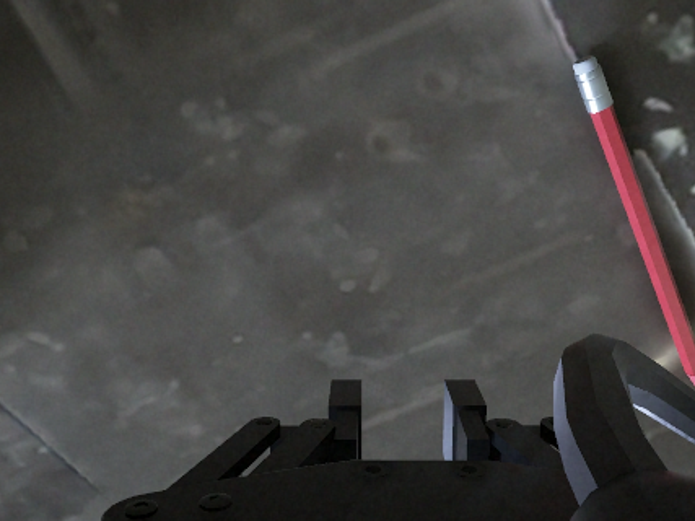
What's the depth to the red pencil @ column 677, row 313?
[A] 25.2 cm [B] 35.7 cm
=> A
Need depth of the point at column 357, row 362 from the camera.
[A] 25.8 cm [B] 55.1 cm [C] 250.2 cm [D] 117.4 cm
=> A
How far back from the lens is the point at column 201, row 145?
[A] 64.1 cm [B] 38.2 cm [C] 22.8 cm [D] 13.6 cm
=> C
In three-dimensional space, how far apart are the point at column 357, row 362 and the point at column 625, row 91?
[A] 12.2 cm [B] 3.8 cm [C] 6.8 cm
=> A
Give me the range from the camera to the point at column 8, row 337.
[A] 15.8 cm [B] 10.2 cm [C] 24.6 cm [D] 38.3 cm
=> C
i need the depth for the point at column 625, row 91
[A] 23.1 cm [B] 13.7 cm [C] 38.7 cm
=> A
